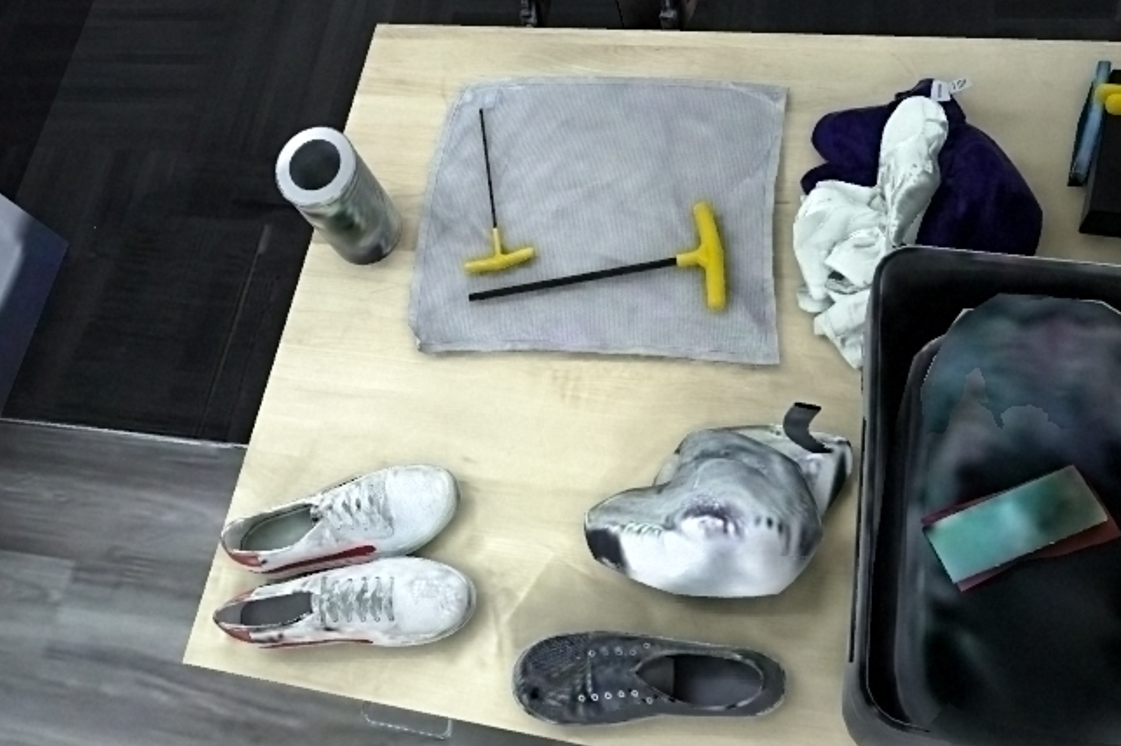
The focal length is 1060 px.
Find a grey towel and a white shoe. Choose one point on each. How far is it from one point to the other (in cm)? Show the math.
Grey towel: at (581, 197), depth ≈ 121.9 cm
White shoe: at (419, 614), depth ≈ 102.6 cm
Offset across the image ≈ 45.0 cm
Depth offset = 121.9 − 102.6 = 19.3 cm
Distance = √(offset across the image² + depth offset²) = √(45.0² + 19.3²) = 49.0 cm
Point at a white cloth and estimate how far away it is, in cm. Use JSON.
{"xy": [898, 203], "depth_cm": 102.0}
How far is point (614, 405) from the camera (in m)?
1.114
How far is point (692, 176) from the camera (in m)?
1.201
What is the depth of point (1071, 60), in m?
1.168
